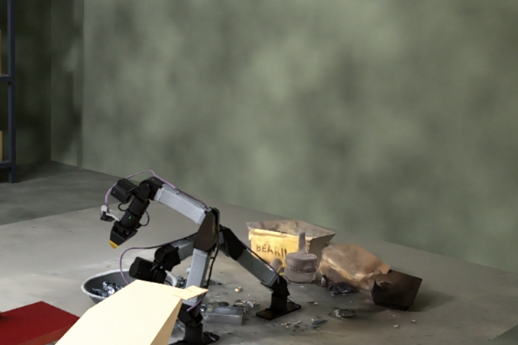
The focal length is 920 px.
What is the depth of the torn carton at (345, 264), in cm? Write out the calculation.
Physical span ≈ 28.8 cm
Opposite edges: (320, 259), (387, 272)
Span in the image = √((387 − 320)² + (272 − 259)²) = 68 px
Depth = focal length × physical span ÷ span in the image = 920 × 28.8 ÷ 68 = 389.6 cm
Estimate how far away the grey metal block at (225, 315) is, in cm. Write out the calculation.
Physical span ≈ 13.7 cm
Opposite edges: (204, 314), (242, 316)
Span in the image = √((242 − 204)² + (316 − 314)²) = 38 px
Depth = focal length × physical span ÷ span in the image = 920 × 13.7 ÷ 38 = 331.7 cm
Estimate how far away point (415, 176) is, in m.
4.361
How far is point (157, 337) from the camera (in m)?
2.410
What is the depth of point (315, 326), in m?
3.300
